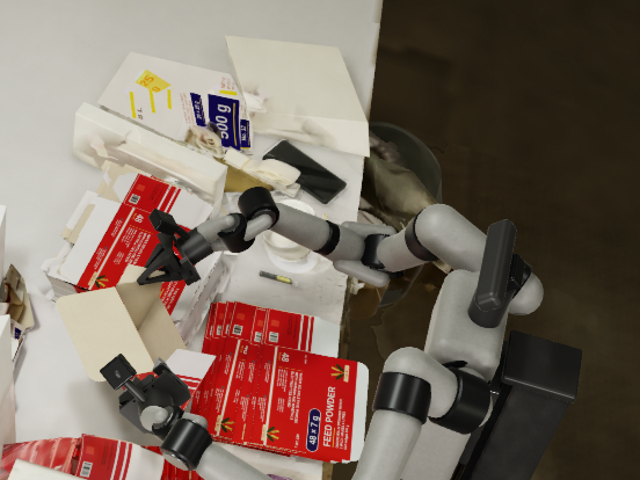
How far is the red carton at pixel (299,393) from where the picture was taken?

3.04 m

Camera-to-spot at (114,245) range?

3.10 m

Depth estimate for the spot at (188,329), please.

3.09 m

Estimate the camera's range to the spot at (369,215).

3.69 m

